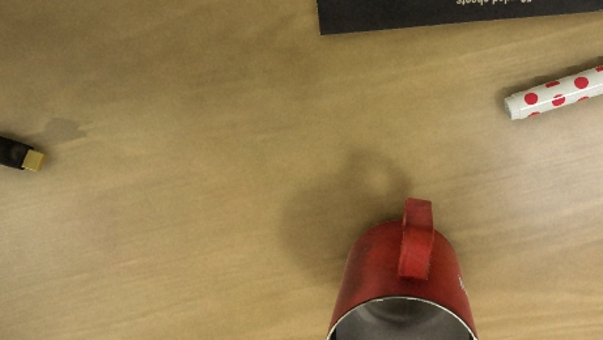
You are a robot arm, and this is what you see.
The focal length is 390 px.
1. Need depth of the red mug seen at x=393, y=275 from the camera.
212 millimetres
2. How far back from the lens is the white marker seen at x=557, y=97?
214 millimetres
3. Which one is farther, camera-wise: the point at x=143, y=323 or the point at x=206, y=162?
The point at x=143, y=323
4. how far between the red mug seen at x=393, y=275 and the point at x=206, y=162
163 millimetres
